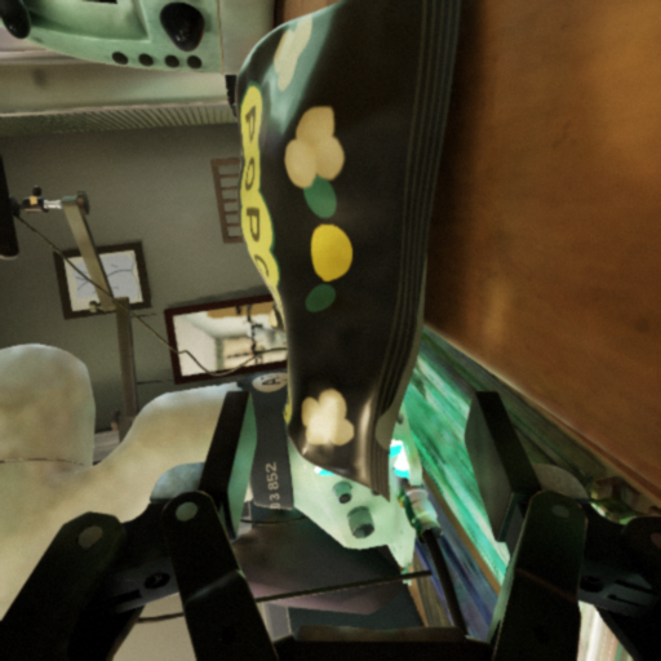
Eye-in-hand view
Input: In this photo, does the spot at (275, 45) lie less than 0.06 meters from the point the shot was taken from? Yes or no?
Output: no
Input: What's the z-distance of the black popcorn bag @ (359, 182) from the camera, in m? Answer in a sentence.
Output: Relative to the camera, the black popcorn bag @ (359, 182) sits at a depth of 0.106 meters.
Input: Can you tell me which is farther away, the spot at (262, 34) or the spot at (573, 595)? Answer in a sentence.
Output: As for the spot at (262, 34) and the spot at (573, 595), the farther away is the spot at (262, 34).
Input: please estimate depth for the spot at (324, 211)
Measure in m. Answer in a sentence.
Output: Relative to the camera, the spot at (324, 211) sits at a depth of 0.115 meters.
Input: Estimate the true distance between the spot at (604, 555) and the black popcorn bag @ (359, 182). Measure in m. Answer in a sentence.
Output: The spot at (604, 555) and the black popcorn bag @ (359, 182) sit about 0.097 meters from each other.
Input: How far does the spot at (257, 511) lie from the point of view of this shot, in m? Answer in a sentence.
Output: The distance between the lens and the spot at (257, 511) is 0.717 meters.
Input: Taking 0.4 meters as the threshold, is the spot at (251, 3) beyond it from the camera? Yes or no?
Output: no
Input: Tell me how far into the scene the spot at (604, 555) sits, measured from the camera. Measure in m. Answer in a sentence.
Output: The estimated depth of the spot at (604, 555) from the camera is 0.098 meters.
